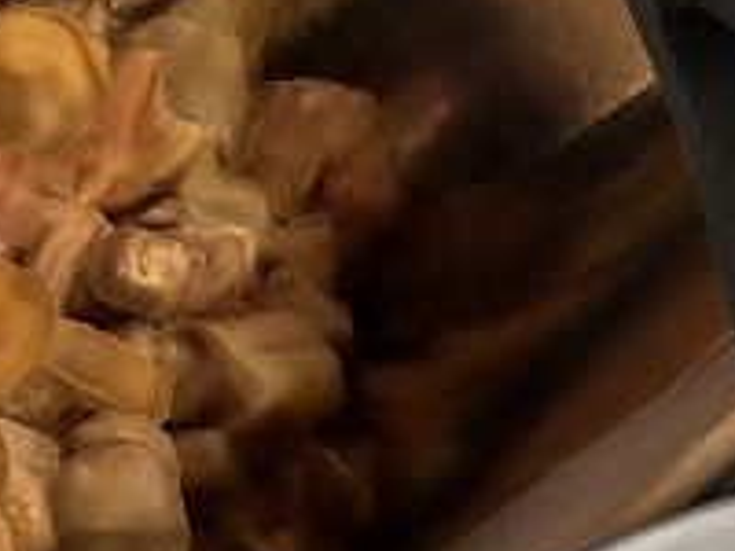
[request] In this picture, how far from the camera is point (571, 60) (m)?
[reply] 1.2
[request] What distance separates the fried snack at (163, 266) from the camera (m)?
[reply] 1.2
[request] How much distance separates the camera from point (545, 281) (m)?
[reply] 1.2
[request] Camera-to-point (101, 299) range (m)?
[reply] 1.2
